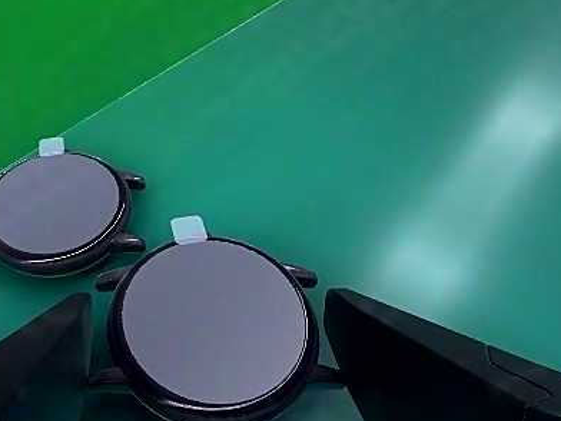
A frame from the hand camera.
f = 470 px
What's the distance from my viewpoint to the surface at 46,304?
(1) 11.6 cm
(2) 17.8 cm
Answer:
(1) 11.6 cm
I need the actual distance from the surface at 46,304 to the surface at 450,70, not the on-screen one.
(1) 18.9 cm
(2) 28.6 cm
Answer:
(1) 18.9 cm
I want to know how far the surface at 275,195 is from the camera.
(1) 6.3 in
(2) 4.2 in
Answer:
(1) 6.3 in
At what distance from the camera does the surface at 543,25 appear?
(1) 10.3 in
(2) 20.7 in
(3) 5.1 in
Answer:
(1) 10.3 in
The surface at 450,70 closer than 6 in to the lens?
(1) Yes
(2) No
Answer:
(2) No
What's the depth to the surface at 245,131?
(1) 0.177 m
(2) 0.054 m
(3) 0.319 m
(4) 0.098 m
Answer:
(1) 0.177 m
